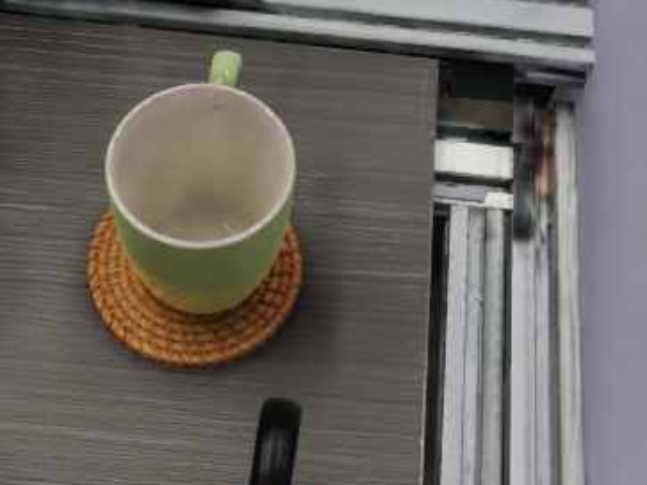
Question: how wide would u say the light green cup at (196, 150) is
I need it in centimeters. Reply in plain English.
Answer: The real width of the light green cup at (196, 150) is roughly 8.7 centimeters.

Question: What depth would a depth sensor at the camera report for the light green cup at (196, 150)? I need it in centimeters. Reply in plain English.
Answer: Along the camera's viewing axis, the light green cup at (196, 150) is 60.0 centimeters out.

